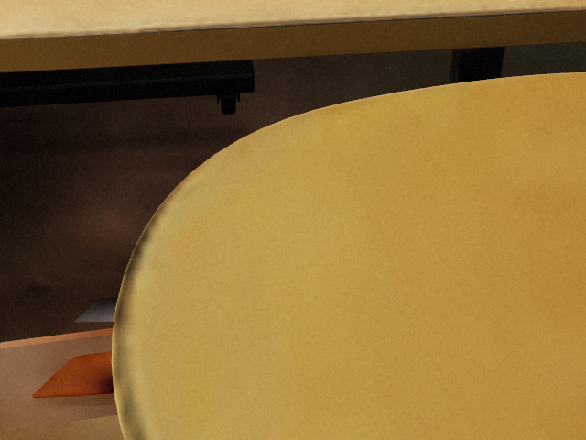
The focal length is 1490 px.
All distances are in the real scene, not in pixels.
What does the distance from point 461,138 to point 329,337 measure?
11.9 cm

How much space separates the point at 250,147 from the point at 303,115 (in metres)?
0.032

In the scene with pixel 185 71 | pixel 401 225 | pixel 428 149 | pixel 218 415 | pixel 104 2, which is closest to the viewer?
pixel 218 415

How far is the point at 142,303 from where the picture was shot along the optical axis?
447 millimetres

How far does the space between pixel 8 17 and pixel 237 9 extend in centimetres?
10.2

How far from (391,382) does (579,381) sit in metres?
0.063

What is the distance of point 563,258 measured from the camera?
1.675 ft

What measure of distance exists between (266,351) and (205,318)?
0.069 ft

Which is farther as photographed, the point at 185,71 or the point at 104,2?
the point at 185,71

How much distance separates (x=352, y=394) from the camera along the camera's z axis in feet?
1.473

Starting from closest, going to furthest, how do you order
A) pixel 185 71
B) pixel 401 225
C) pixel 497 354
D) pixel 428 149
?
pixel 497 354, pixel 401 225, pixel 428 149, pixel 185 71

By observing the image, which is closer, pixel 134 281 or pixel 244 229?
pixel 134 281

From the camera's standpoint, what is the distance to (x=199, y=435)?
42.1cm

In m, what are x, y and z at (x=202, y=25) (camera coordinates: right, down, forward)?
(-0.040, -0.086, 0.661)

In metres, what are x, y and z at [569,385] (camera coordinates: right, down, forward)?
(0.088, 0.052, 0.471)

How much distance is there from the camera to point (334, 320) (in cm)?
46.7

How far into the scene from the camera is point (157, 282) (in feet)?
1.490

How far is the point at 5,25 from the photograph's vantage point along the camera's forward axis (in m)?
0.660

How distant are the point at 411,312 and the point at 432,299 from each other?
0.010 meters

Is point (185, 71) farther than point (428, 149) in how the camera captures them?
Yes

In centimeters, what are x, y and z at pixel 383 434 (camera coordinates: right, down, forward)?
(2.7, 6.3, 44.2)

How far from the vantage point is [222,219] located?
1.579 feet

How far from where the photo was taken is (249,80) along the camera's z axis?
1.720 m
